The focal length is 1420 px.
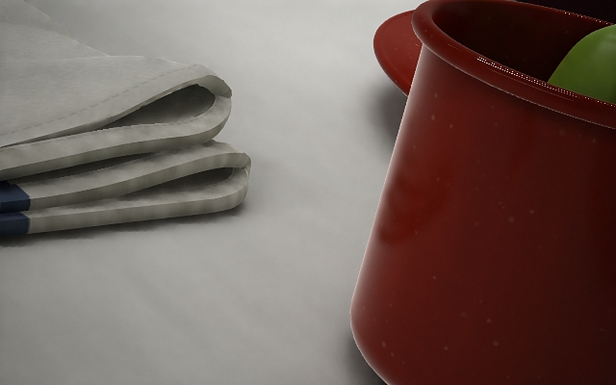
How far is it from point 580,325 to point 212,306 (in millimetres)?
95

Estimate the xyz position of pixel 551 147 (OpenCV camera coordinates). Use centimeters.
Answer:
(4.9, -0.9, 28.9)

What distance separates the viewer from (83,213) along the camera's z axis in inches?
14.50

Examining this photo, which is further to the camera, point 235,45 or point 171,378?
point 235,45

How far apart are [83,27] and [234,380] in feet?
0.819

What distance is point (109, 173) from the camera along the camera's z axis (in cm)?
38.2

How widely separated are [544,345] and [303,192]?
0.481ft

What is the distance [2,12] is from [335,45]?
175 mm

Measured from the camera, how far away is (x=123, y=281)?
1.150 feet

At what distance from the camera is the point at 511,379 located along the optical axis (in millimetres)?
306

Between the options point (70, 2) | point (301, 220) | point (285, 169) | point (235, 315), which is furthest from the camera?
point (70, 2)

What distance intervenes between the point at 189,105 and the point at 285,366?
0.383ft

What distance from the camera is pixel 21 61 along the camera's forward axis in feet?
1.385

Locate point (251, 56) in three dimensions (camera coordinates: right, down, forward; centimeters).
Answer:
(-2.2, -5.3, 55.5)

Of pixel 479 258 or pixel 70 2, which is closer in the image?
pixel 479 258

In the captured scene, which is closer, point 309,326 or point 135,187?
point 309,326

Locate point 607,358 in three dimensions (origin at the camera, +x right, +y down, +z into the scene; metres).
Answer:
(0.064, 0.036, 0.305)

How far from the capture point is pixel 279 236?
0.400 m

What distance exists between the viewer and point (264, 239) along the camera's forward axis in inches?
15.56

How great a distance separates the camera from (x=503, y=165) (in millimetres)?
295

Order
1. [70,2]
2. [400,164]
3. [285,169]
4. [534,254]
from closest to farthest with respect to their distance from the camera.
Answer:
[534,254]
[400,164]
[285,169]
[70,2]

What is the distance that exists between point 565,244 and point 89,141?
144 mm

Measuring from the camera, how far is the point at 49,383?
299 millimetres
